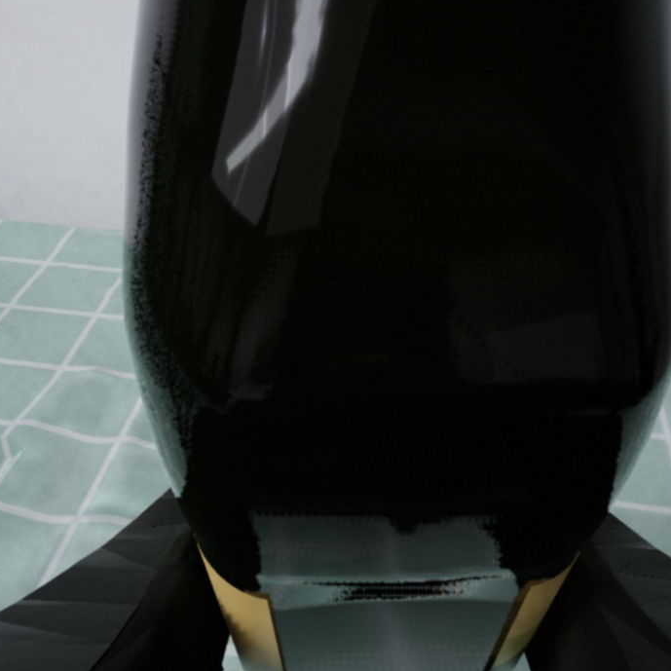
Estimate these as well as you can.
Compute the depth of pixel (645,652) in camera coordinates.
roughly 2.2 inches
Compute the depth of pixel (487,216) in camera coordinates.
roughly 1.5 inches
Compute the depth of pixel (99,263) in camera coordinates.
roughly 14.3 inches
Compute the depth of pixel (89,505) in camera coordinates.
roughly 9.3 inches
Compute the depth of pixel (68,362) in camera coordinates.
roughly 11.9 inches
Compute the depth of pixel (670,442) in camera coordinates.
roughly 10.1 inches
